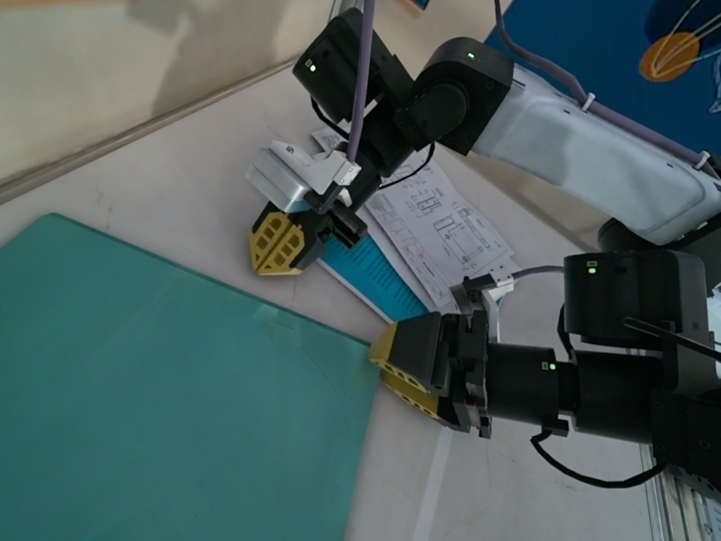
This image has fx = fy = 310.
Prompt: which one closer to camera, the spot at [647, 144] or the spot at [405, 403]?
Response: spot at [647, 144]

Prompt: Give me the range from the camera to the spot at [173, 449]. (Unit: metres)
Response: 0.210

Prompt: Say which is more distant from the camera: the spot at [146, 255] or the spot at [160, 154].
Response: spot at [160, 154]

Prompt: For this image, determine the depth of the spot at [98, 420]. (Unit: metres)
Response: 0.201

Prompt: What is the Euclidean distance between the spot at [647, 144] and the spot at [173, 449]? (Unit: metres)
Response: 0.402

Prompt: What is the distance between the spot at [405, 403] and the spot at [569, 307], measured point to point? (Unit: metres)
Response: 0.169

